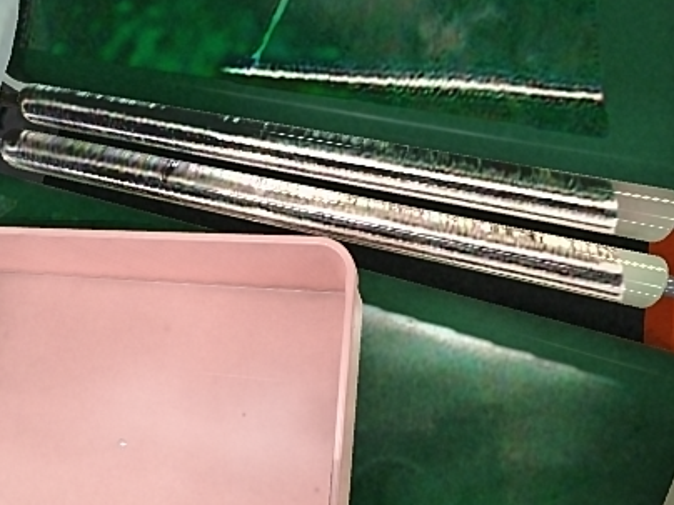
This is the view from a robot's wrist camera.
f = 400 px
- distance camera to pixel (40, 467): 26 cm
- depth gap pixel (518, 305) vs pixel (252, 445): 5 cm
- pixel (227, 345) distance from viewpoint: 25 cm
